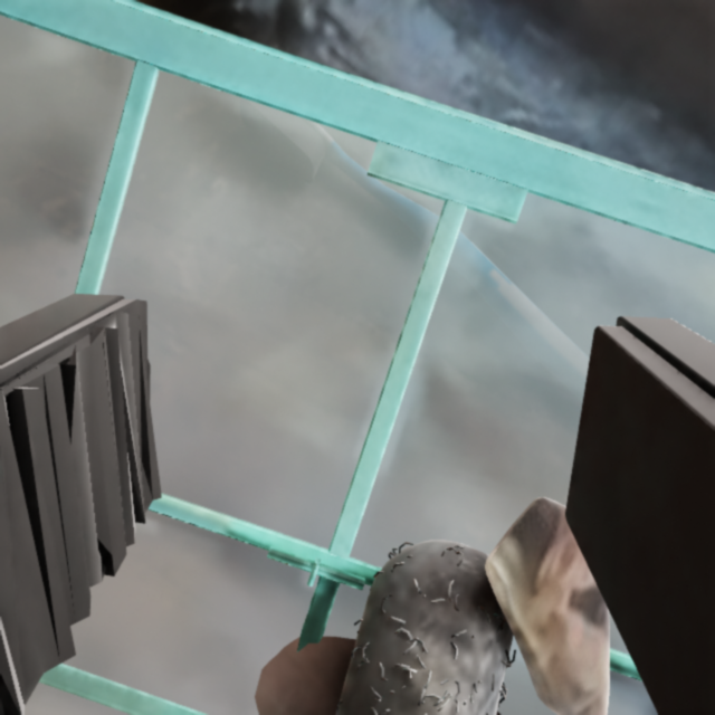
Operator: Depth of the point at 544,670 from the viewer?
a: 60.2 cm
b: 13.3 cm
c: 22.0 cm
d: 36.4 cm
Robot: b: 13.3 cm
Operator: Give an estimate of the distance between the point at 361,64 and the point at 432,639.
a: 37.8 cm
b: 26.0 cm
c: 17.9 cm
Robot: c: 17.9 cm
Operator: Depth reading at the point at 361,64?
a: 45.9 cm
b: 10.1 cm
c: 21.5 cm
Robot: c: 21.5 cm
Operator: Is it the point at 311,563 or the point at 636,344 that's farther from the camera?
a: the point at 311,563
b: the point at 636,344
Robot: a: the point at 311,563
